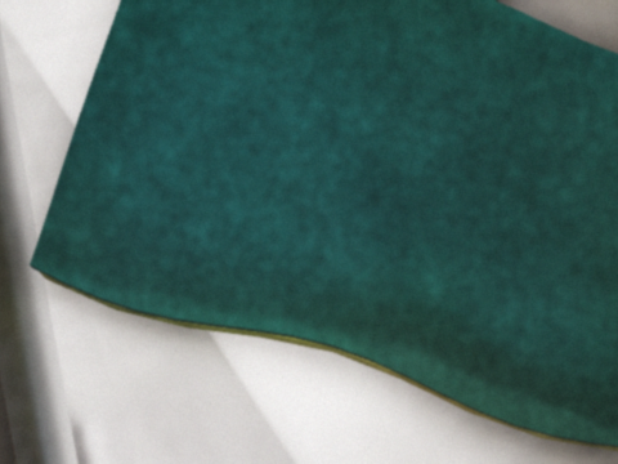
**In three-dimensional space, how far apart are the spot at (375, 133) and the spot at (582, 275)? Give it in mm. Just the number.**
46

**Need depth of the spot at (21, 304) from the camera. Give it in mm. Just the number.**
404

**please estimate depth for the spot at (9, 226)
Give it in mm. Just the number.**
408

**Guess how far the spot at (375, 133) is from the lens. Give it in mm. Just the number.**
396

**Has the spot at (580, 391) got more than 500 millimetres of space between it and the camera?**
Nope.

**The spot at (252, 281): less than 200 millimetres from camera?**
Nope.

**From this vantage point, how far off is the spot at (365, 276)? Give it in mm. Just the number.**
392

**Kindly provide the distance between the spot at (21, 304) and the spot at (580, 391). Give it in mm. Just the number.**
105

